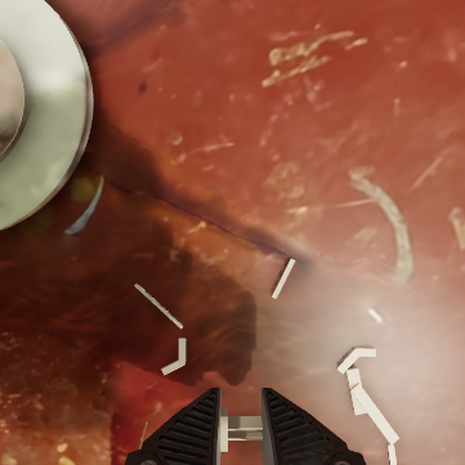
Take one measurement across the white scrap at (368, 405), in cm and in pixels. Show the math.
Physical span ≈ 3.6 cm
Opposite edges: (354, 385), (395, 441)
Apparent span = √((395 − 354)² + (441 − 385)²) = 69 px
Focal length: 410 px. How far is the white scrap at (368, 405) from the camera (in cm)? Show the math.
Depth = focal length × physical span / apparent span = 410 × 3.6 / 69 = 21.4 cm
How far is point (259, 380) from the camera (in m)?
0.208
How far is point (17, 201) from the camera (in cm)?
19.6
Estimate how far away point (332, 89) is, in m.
0.208
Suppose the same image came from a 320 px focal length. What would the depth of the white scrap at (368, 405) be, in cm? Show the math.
Depth = focal length × physical span / apparent span = 320 × 3.6 / 69 = 16.7 cm
